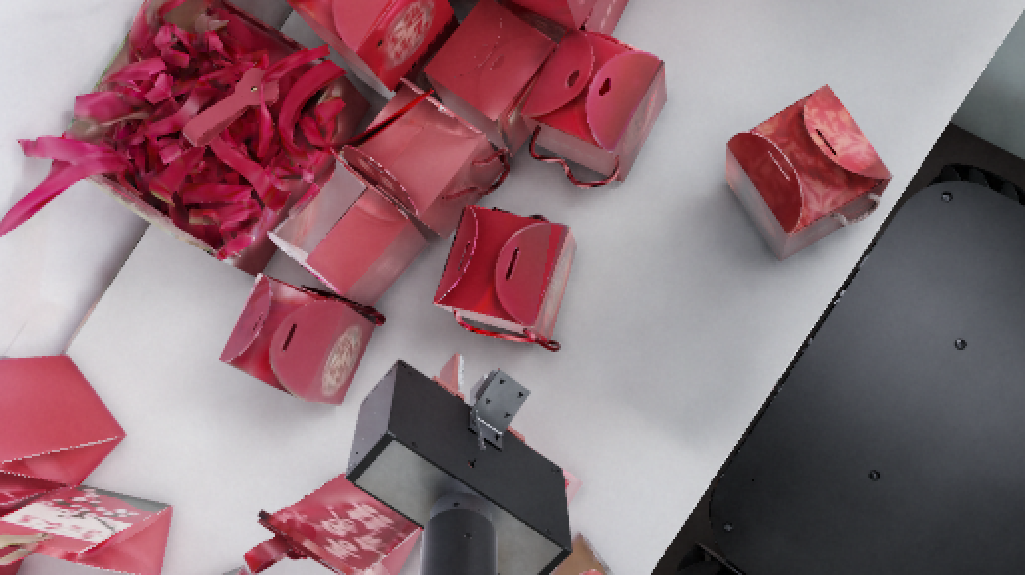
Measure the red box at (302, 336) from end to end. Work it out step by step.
True span ≈ 9.9 cm
Edge pixels: (279, 389), (324, 290)
Span in the image = √((324 − 279)² + (389 − 290)²) = 109 px
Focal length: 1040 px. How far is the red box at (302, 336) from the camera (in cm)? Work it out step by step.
Depth = focal length × true span ÷ span in the image = 1040 × 9.9 ÷ 109 = 94.5 cm
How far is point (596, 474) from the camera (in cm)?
91.4
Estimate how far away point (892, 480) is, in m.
1.242
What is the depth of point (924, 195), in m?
1.283
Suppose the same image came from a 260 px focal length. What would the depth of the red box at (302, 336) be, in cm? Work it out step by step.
Depth = focal length × true span ÷ span in the image = 260 × 9.9 ÷ 109 = 23.6 cm
